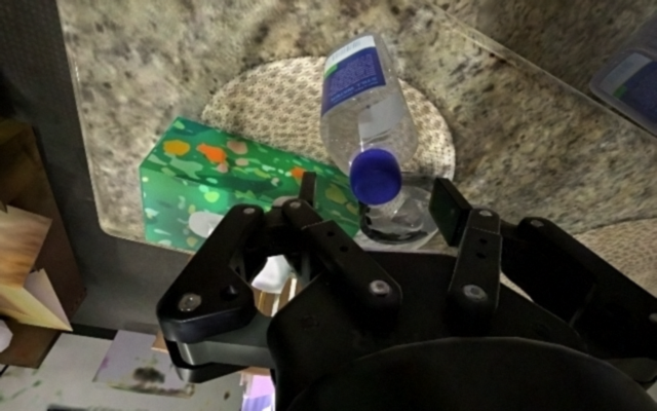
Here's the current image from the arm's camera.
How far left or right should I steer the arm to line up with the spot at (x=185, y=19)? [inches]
Around 6.3 inches left.
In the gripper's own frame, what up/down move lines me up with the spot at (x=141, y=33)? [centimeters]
The gripper's vertical error to the spot at (x=141, y=33), expressed in its own frame, is 8.2 centimeters up.
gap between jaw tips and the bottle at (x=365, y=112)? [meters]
That's about 0.045 meters.
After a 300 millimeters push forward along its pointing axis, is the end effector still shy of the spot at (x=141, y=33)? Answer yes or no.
no
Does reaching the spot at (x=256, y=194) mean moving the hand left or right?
The spot at (x=256, y=194)? left.
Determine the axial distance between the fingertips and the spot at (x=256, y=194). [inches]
4.3 inches forward.
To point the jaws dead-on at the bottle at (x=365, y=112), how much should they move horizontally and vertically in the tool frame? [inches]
It's 0.1 inches left and 1.5 inches up in the gripper's frame.
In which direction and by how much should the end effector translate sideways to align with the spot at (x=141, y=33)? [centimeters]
20.6 centimeters left, roughly.
